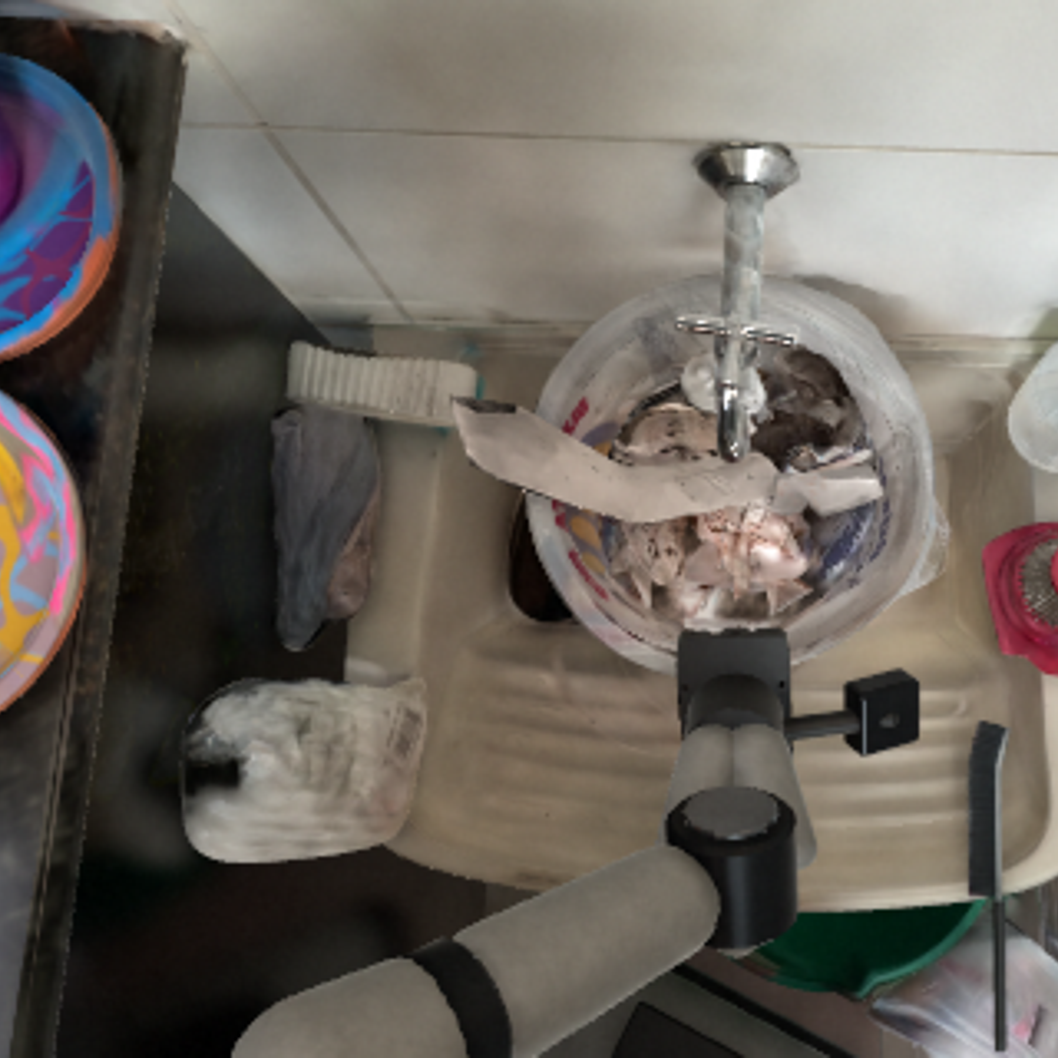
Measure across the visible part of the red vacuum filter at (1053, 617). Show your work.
Real size ≈ 11.4 cm
Edges: (1053, 522), (1053, 677)
Size in the image = 677 - 522 = 155 px
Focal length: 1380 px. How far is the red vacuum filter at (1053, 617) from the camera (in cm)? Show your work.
Distance = focal length × real size / size in the image = 1380 × 11.4 / 155 = 101.5 cm
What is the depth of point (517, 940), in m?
0.578
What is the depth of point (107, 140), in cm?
60.0
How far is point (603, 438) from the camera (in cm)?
98.8
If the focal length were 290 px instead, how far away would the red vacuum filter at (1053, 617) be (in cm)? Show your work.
Distance = focal length × real size / size in the image = 290 × 11.4 / 155 = 21.3 cm
